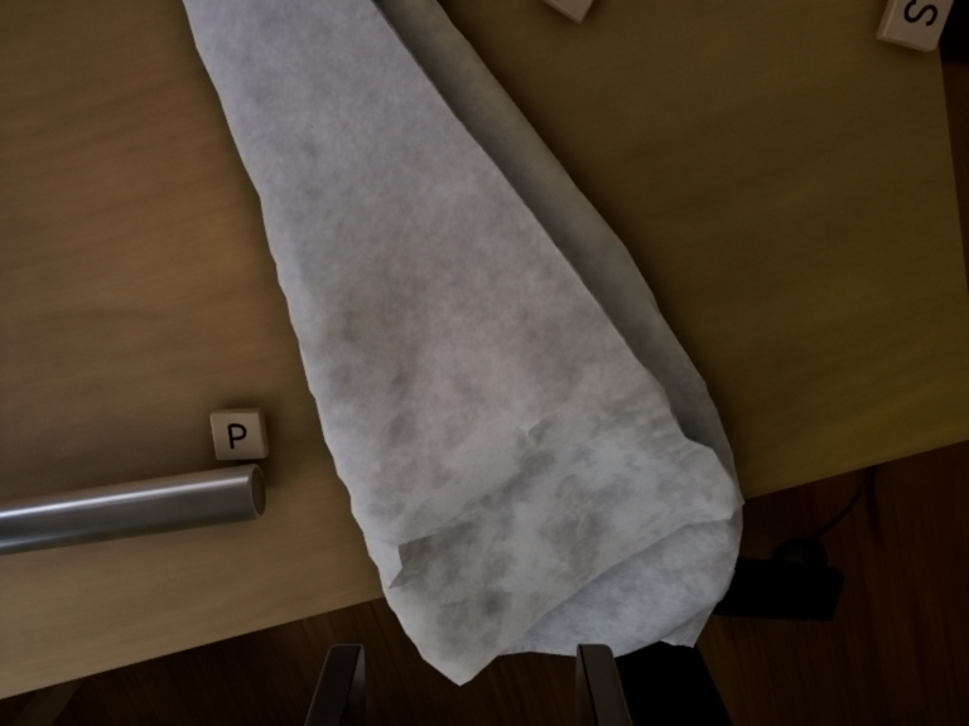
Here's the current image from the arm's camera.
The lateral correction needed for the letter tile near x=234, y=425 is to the left.
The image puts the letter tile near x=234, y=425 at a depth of 11 inches.
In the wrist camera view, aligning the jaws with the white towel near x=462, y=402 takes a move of 0 inches left and 1 inch up.
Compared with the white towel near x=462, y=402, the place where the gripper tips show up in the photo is lower.
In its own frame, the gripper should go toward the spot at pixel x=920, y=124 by 6 inches right and 5 inches up.
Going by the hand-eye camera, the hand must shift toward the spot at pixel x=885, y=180 up.
